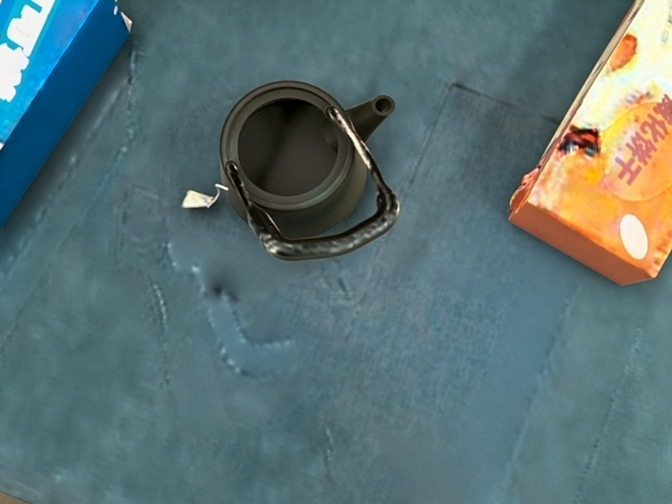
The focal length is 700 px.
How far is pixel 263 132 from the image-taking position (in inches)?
18.28

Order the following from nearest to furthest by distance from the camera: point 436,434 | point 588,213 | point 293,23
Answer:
point 588,213 → point 436,434 → point 293,23

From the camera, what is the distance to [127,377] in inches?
17.68

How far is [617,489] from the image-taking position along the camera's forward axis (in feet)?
1.429

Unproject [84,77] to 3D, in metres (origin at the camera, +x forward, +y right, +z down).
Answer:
(0.455, -0.163, -0.113)

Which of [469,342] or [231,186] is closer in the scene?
[231,186]

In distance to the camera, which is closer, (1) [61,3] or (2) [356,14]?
(1) [61,3]

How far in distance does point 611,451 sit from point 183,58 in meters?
0.378

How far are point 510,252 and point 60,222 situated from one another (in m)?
0.296

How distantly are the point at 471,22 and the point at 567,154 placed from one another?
0.125m

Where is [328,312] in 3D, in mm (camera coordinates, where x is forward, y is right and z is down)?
(452, -5, 39)

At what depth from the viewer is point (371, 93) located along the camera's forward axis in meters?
0.471

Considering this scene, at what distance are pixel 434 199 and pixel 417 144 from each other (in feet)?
0.127

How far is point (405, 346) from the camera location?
449mm

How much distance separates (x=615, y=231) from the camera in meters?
0.406

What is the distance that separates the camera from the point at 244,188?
1.307 ft

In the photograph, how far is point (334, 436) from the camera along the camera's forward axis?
0.443 m
